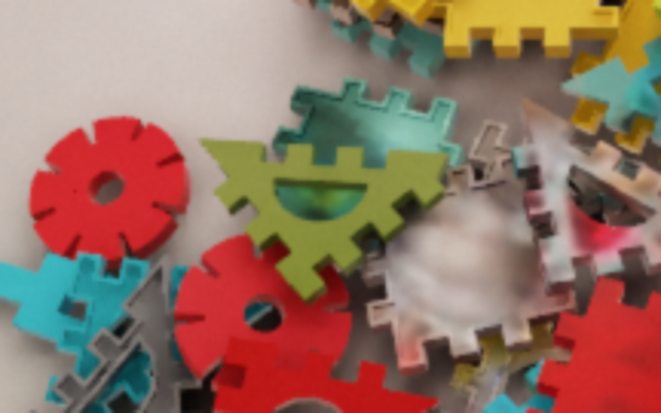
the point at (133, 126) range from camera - 45 cm
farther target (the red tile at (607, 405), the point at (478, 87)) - The point at (478, 87)
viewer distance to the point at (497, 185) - 41 cm
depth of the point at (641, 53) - 42 cm
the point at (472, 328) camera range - 39 cm
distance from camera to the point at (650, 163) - 41 cm
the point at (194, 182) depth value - 44 cm
